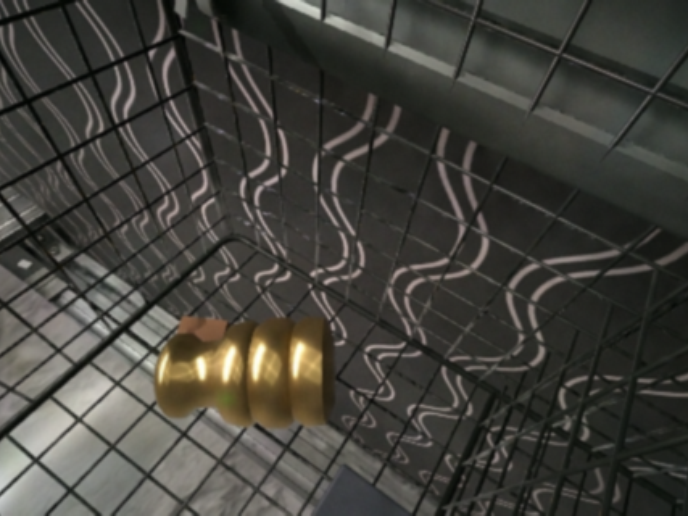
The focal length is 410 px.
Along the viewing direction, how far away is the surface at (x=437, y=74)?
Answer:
6.5 centimetres
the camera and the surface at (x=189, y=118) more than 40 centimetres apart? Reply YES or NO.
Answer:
NO
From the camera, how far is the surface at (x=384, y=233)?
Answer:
15.7 centimetres
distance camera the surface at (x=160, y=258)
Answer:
34.8 centimetres
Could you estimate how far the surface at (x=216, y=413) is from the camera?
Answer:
40.3 centimetres
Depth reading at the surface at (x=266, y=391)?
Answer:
9.7 centimetres
